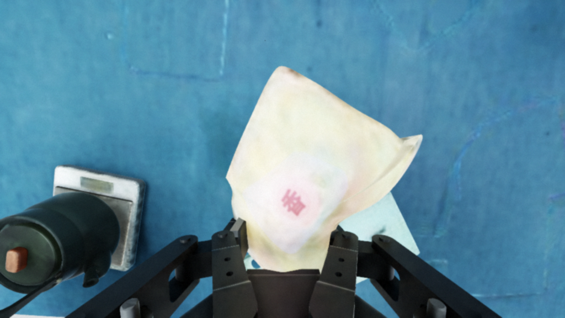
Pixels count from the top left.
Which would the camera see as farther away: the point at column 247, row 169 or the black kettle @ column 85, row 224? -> Probably the black kettle @ column 85, row 224.
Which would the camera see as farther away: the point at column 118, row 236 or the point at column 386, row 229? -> Probably the point at column 118, row 236.
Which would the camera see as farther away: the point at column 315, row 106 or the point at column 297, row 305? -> Probably the point at column 315, row 106.
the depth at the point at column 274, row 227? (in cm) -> Around 11.4 cm.
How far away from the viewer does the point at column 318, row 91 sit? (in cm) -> Its depth is about 12.2 cm.
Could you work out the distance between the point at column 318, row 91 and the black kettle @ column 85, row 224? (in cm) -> It's about 26.3 cm.
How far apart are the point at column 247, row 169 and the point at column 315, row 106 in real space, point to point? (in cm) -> It's about 5.7 cm.
